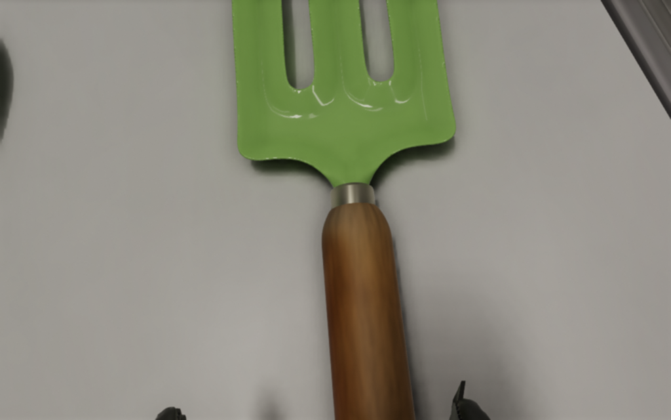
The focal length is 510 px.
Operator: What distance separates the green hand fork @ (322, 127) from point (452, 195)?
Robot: 4.9 cm
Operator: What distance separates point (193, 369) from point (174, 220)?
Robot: 4.9 cm
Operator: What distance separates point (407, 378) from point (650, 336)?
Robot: 7.8 cm
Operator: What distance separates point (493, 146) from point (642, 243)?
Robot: 5.7 cm
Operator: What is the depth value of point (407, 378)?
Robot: 13.9 cm
